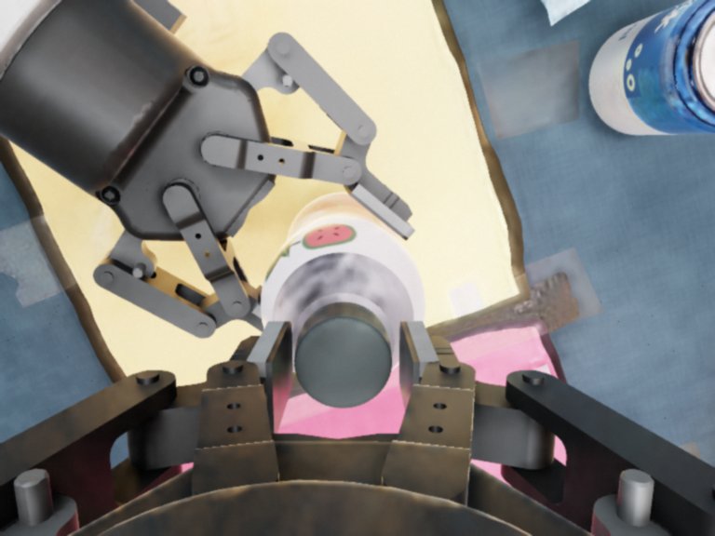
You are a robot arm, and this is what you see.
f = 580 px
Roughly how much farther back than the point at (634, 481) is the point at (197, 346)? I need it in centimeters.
Around 29.9 centimetres

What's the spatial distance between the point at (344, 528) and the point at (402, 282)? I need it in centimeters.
Around 16.6 centimetres

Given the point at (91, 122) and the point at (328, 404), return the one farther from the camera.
The point at (91, 122)

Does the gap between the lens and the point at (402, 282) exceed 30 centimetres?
No

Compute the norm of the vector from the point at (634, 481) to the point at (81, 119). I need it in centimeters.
Around 20.4 centimetres

